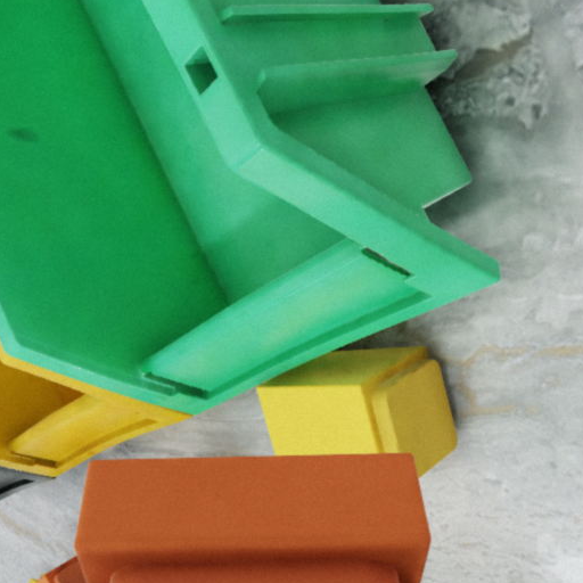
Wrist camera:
Which is the far one, point (334, 133) or the green container @ (206, 197)? green container @ (206, 197)
Which is the far one, point (101, 565) or point (3, 400)? point (3, 400)
Which is the far one, point (278, 79) or point (446, 461)? point (446, 461)
